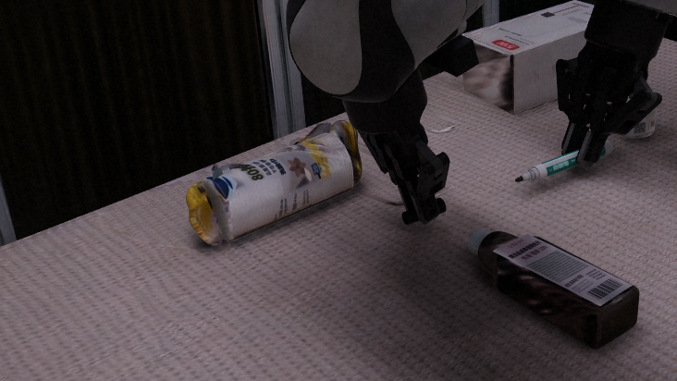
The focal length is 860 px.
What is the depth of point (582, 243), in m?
0.82
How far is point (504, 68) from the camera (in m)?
1.07
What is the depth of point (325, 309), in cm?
77.2
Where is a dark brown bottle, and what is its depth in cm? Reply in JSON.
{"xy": [560, 295], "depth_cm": 69.5}
